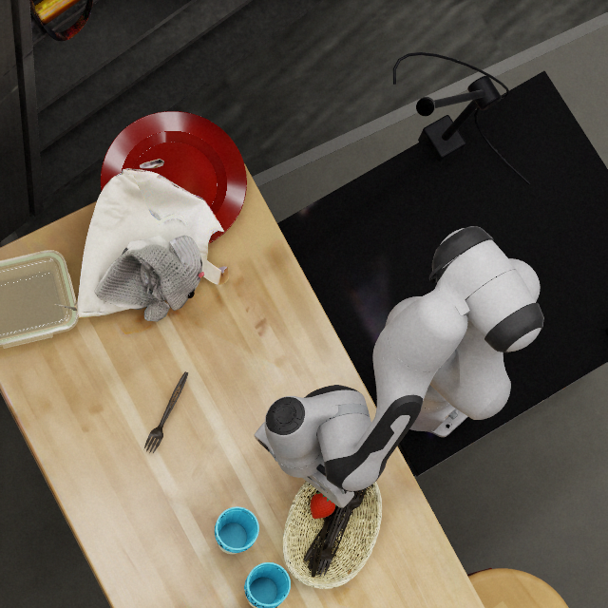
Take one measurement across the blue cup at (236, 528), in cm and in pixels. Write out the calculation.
True size ≈ 7.6 cm
Endpoints: (221, 513), (252, 543)
Size in the image = √((252 - 221)² + (543 - 513)²) = 43 px
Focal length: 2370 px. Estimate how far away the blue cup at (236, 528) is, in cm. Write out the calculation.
Depth = focal length · true size / size in the image = 2370 · 7.6 / 43 = 418.9 cm
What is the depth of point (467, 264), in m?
3.819
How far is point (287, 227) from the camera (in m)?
4.531
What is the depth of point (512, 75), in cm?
558.3
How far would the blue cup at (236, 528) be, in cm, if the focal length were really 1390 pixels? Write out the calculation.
Depth = focal length · true size / size in the image = 1390 · 7.6 / 43 = 245.7 cm
